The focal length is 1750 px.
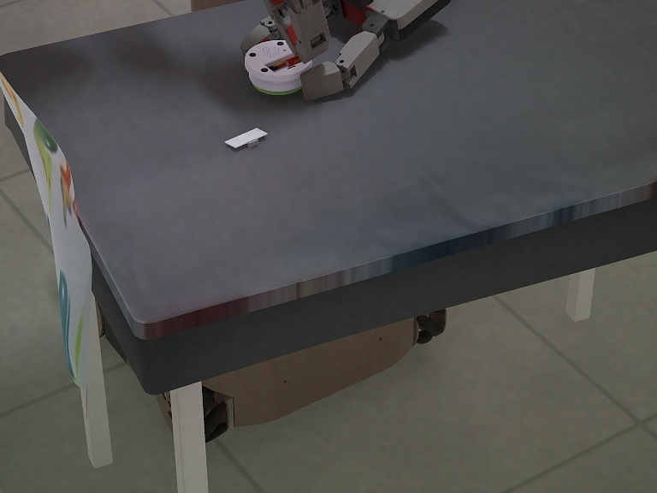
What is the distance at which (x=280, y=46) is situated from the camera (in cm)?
231.0

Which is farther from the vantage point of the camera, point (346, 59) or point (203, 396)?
point (203, 396)

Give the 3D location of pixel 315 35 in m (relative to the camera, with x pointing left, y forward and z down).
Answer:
(0.016, 2.174, -0.262)

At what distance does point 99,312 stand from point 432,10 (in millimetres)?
892

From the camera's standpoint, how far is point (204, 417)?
284.7 cm

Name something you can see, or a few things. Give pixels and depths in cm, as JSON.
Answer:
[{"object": "white battery compartment cover", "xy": [253, 140], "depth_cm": 220.1}]

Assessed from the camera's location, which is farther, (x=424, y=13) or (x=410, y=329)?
(x=410, y=329)

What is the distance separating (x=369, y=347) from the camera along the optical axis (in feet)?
9.288

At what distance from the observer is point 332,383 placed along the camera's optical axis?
9.277ft

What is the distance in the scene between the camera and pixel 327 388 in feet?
9.272

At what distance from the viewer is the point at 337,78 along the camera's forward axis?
89.10 inches

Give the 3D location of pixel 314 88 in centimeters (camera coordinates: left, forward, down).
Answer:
(1.8, 226.5, -20.4)

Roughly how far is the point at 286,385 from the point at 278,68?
662 mm

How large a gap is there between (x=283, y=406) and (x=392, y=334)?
0.217 meters

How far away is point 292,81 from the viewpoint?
227.1 centimetres

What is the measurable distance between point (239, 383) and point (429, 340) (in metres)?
0.396

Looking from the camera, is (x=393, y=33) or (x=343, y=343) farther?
(x=343, y=343)

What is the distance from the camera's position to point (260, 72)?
88.99 inches
